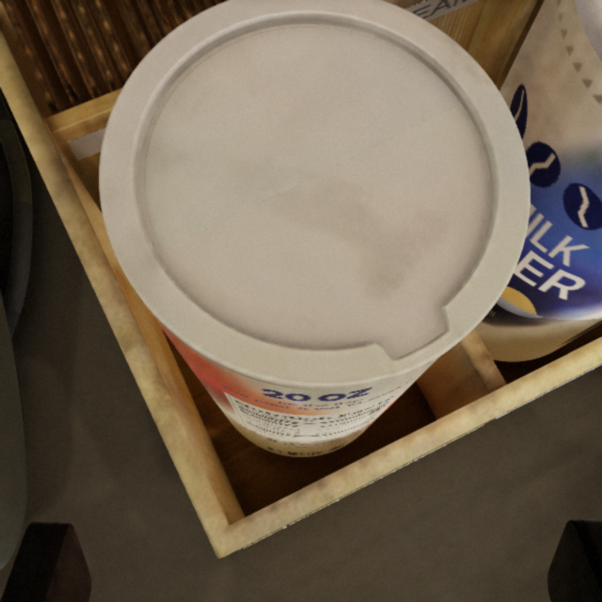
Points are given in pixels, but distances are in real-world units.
the point at column 442, row 501 / the point at column 254, row 80 distance: 21.1 cm
camera proximity the point at column 254, row 80 vs the point at column 442, row 501: the point at column 254, row 80
the point at column 186, row 518 camera range: 28.0 cm
